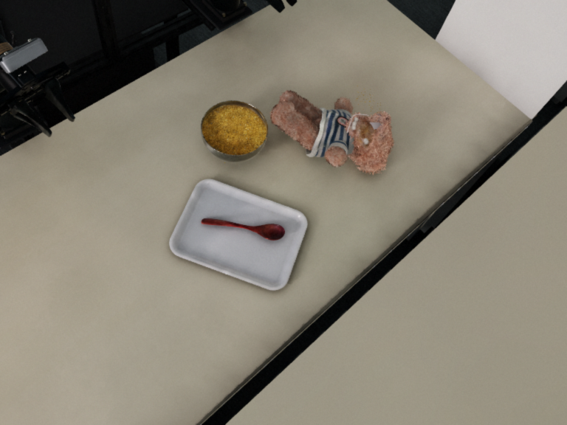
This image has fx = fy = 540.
range to the yellow millet @ (234, 128):
1.2 metres.
farther object (the surface at (120, 342) | the surface at (356, 152)):
The surface at (356, 152).
deeper object, the surface at (264, 20) vs the teddy bear @ (332, 128):
The surface at (264, 20).
the white tray @ (245, 262) depth:
1.1 metres.
the surface at (100, 29) distance to camera:
1.3 metres.
est. distance the yellow millet @ (234, 128) to the white tray @ (245, 262):
0.3 metres.
camera-nearest of the surface at (356, 128) and the surface at (35, 301):
The surface at (35, 301).
range to the surface at (240, 94):
1.3 metres.
